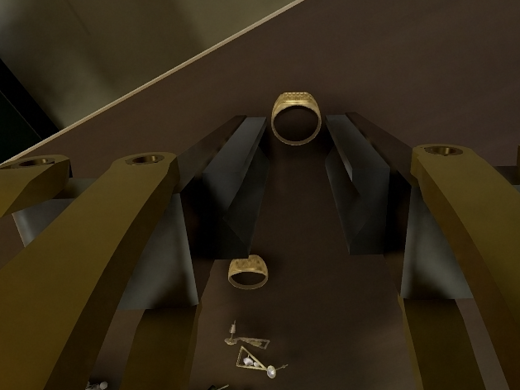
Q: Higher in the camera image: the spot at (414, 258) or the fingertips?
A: the fingertips
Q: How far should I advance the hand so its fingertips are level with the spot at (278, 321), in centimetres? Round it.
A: 2
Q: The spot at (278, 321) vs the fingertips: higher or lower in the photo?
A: lower
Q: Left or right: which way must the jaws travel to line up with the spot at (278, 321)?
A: left
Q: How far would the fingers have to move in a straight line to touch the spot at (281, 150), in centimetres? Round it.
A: 1
